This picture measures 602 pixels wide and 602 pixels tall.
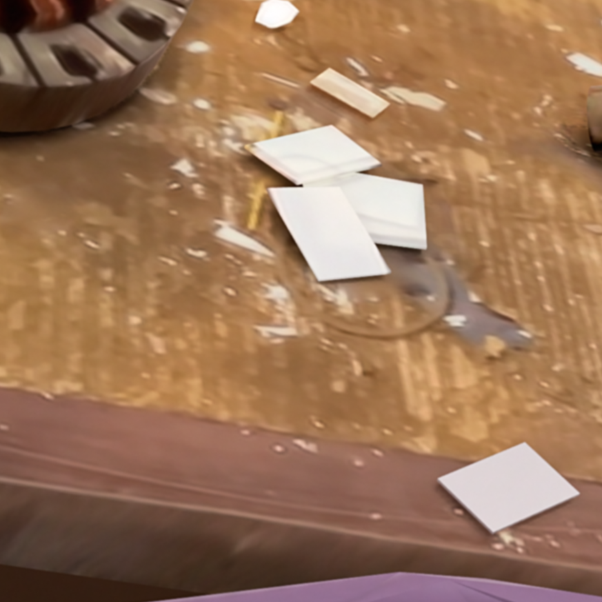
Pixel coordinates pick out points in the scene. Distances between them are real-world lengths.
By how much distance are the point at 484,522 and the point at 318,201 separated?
95 mm

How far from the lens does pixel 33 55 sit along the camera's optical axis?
1.724 ft

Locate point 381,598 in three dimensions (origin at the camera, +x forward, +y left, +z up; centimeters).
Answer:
(20.1, -0.7, -2.4)

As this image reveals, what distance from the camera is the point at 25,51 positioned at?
52.5cm

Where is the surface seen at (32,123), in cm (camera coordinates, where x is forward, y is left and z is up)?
(52.8, 5.8, 3.8)

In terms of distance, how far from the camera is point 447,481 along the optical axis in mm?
476

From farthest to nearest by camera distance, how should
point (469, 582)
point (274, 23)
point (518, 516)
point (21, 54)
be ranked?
point (274, 23)
point (21, 54)
point (518, 516)
point (469, 582)

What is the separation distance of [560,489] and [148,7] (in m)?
0.152

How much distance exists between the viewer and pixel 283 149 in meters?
0.547

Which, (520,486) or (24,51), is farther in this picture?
(24,51)

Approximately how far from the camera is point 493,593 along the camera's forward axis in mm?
209

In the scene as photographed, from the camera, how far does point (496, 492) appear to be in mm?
477

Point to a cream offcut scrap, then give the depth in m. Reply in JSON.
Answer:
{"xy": [332, 87], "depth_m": 0.576}

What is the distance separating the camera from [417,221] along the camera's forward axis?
0.542 meters

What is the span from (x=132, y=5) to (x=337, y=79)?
2.17 inches

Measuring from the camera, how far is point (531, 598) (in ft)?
0.696

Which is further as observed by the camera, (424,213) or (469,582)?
(424,213)

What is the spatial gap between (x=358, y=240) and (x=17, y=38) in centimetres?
8.5
